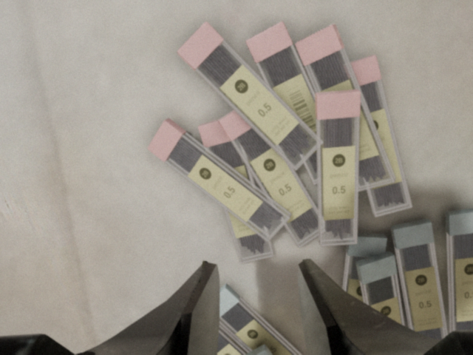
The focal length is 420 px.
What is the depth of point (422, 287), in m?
0.21
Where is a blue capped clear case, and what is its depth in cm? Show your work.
Position in the image: (414, 281)
Edge pixels: (401, 284), (439, 278)
Size in the image = √((439 − 401)² + (284 − 278)²) = 38 px
Real size ≈ 1.9 cm
Distance = focal length × real size ÷ size in the image = 420 × 1.9 ÷ 38 = 21.0 cm
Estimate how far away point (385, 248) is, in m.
0.21
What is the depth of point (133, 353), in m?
0.08
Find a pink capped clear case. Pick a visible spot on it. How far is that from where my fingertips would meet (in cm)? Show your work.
Where the fingertips would meet: at (255, 258), depth ≈ 14.4 cm
Pink capped clear case: at (260, 217), depth ≈ 19.7 cm
Forward = object depth − fingertip depth = 19.7 − 14.4 = 5.3 cm
Right of the fingertips ≈ 0.5 cm
Down from the fingertips ≈ -0.9 cm
Total distance = √(forward² + right² + down²) = √(5.3² + 0.5² + (-0.9)²) = 5.4 cm
